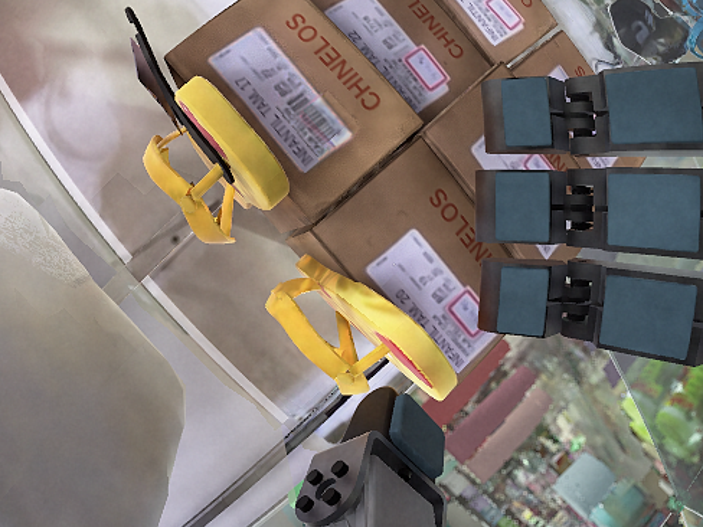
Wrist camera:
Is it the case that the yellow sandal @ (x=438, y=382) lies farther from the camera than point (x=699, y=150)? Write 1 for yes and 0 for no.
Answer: 1
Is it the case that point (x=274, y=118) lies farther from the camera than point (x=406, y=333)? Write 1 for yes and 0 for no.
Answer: 1
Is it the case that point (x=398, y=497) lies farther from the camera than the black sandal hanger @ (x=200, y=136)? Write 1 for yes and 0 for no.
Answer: 0
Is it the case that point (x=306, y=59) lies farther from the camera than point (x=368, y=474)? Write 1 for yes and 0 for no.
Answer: 1
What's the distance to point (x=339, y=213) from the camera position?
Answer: 16.0 cm
